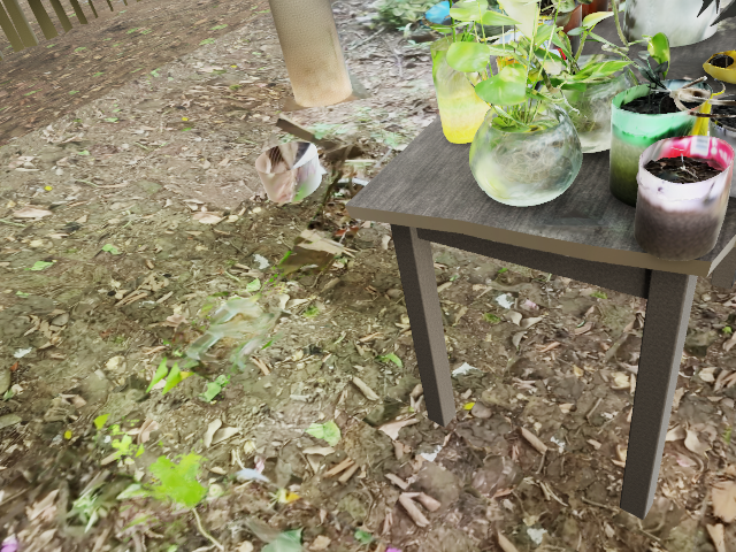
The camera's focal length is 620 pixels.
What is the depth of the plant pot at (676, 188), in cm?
77.7
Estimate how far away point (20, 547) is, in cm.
144.1
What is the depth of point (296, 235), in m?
2.23
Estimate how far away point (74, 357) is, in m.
1.95
